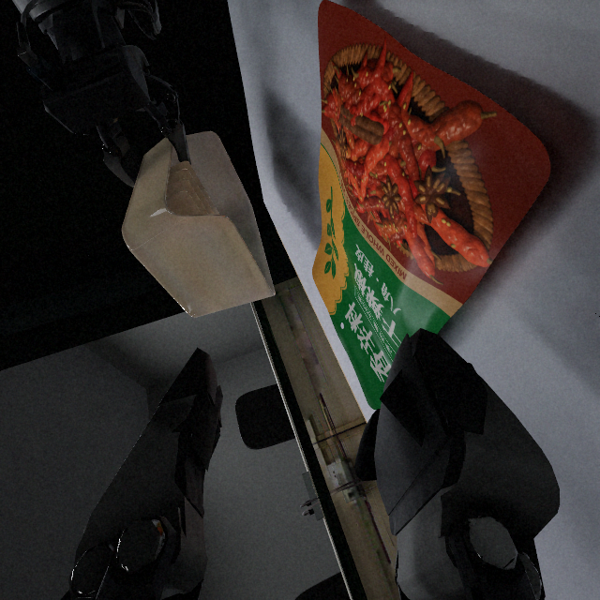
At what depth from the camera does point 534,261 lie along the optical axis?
11.2 centimetres

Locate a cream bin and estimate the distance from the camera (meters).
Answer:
(198, 217), 0.264 meters

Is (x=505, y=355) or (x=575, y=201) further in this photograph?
(x=505, y=355)

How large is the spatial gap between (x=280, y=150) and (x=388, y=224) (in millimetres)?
286

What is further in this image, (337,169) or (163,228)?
(163,228)

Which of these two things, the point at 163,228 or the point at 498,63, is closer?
the point at 498,63

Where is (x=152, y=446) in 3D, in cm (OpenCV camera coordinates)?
(-3.4, 3.4, 7.3)

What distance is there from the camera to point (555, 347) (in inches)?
4.52

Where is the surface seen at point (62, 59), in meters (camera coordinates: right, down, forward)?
(-0.176, -0.178, 0.234)

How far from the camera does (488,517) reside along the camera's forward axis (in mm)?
53

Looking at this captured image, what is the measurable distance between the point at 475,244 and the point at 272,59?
31.0cm

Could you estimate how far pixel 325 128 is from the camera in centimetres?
22.0

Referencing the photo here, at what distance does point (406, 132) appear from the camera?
0.13m

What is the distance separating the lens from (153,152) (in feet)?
1.26

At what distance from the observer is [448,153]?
0.12m

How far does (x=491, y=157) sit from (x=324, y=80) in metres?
0.14

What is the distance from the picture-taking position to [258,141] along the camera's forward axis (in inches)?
20.51

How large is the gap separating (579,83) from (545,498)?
10.0cm
